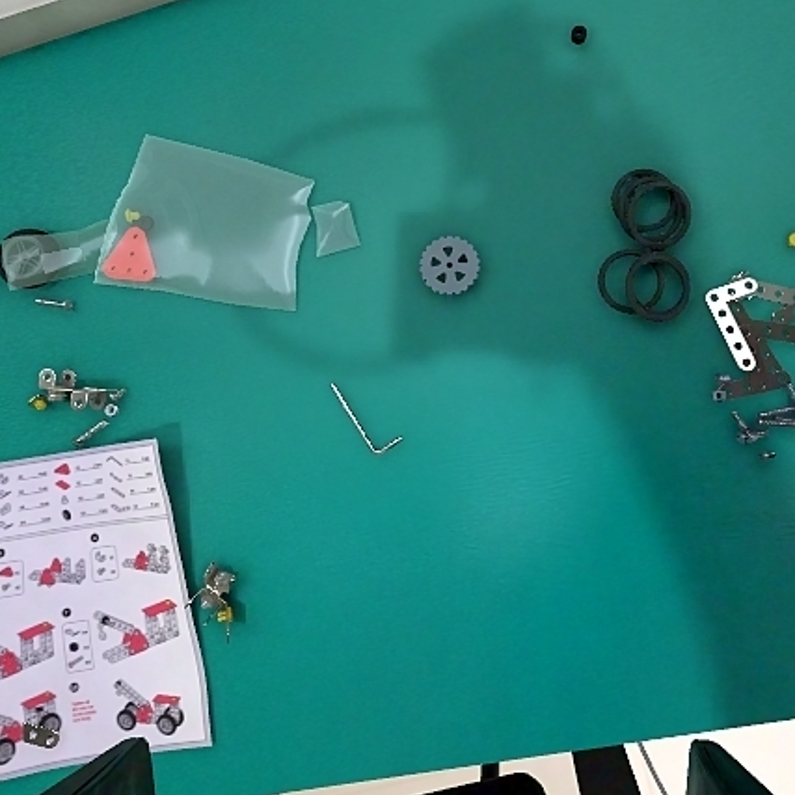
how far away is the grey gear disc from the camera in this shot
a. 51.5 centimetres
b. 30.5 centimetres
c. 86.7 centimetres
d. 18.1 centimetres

b.

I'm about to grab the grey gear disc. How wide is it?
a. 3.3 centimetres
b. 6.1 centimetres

a.

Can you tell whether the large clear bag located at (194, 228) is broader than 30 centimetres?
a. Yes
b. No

b.

